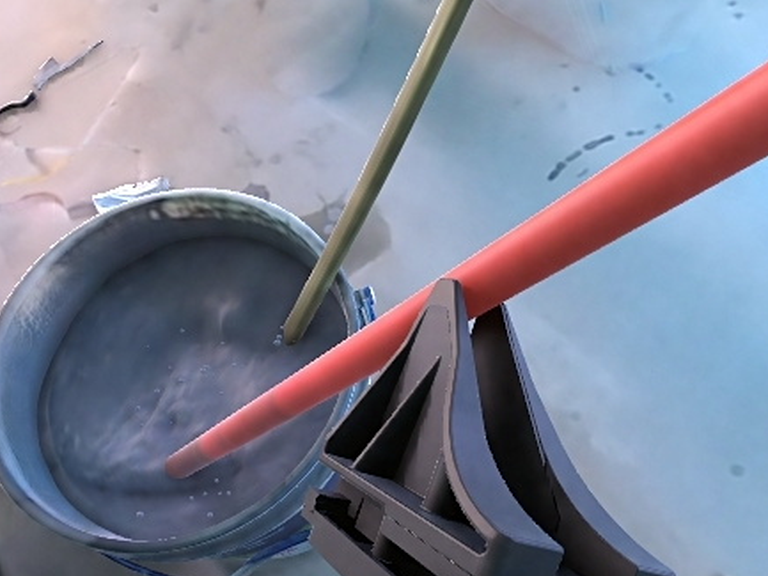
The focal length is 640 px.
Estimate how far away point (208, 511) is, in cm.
48.8
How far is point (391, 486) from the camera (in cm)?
20.2
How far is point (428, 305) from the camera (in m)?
0.24
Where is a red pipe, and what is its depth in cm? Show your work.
Position in the image: (671, 176)
Edge pixels: (701, 104), (744, 169)
Span in the image = √((744 - 701)² + (169 - 104)²) = 78 px
True span ≈ 2.0 cm
Depth = focal length × true span / span in the image = 640 × 2.0 / 78 = 16.4 cm
